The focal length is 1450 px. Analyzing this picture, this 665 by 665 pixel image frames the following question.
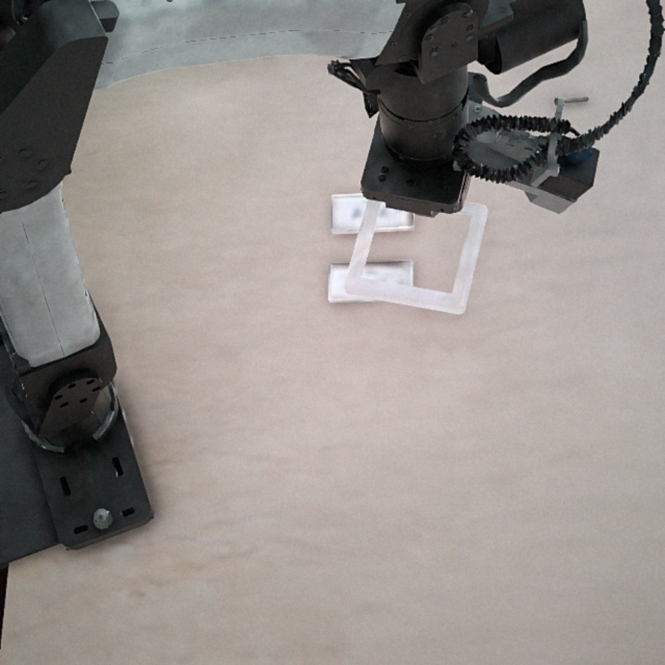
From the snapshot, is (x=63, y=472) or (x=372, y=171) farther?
(x=63, y=472)

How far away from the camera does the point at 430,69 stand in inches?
32.20

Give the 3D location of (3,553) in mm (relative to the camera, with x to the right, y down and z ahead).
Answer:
(-234, 157, 1032)

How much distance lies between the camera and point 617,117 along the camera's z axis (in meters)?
0.895

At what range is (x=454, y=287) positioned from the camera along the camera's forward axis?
1.003 metres

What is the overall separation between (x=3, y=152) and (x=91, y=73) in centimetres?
6.1

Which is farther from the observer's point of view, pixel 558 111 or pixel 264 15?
pixel 558 111

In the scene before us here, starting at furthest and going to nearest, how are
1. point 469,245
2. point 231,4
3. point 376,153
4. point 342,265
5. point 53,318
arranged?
1. point 342,265
2. point 469,245
3. point 376,153
4. point 53,318
5. point 231,4

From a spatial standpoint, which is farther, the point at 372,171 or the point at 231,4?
the point at 372,171

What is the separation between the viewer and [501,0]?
0.839 m

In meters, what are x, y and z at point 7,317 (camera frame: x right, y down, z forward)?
(-0.197, -0.009, 0.880)

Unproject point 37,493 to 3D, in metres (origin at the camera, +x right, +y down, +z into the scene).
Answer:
(-0.213, 0.116, 1.047)

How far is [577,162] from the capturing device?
931mm

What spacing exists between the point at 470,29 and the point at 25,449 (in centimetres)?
47.2

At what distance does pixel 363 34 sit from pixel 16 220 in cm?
21.2

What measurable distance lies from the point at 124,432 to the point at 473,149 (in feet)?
1.075

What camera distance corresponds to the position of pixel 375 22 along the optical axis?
767mm

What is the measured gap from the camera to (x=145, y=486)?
1035mm

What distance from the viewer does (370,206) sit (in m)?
1.038

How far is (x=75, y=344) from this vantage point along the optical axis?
91.8 centimetres

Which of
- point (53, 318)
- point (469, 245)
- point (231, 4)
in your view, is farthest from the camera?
point (469, 245)

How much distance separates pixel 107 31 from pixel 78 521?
0.450m

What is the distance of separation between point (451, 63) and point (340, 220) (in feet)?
0.988
